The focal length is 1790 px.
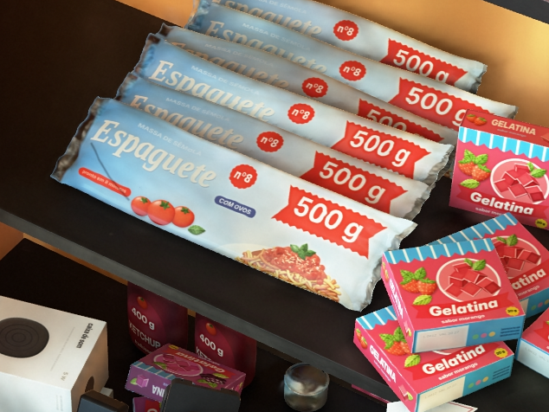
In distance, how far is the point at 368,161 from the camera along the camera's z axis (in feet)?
4.91

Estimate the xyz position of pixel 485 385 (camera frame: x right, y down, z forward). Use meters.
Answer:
(0.161, 0.137, 1.366)

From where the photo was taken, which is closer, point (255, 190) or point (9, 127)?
point (255, 190)

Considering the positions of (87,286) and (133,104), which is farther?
(87,286)

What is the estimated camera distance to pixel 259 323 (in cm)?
141.0

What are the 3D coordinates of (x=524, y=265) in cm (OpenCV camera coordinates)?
(20.0, 4.7, 143.2)

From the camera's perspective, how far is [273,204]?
4.761ft

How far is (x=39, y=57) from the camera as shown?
165.3cm

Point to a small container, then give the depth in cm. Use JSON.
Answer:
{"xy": [310, 398], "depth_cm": 183.5}

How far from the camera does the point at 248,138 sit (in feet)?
4.96

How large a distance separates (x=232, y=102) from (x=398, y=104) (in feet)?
0.47

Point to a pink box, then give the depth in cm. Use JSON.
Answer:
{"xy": [463, 365], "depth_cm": 134.8}

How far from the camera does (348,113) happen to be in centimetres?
151.8

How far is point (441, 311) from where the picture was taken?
135.4cm

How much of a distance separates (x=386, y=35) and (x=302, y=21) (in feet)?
0.27

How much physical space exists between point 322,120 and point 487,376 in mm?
283

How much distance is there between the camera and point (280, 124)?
1523 mm

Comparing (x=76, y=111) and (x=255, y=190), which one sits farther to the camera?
(x=76, y=111)

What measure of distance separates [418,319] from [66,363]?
45.6 cm
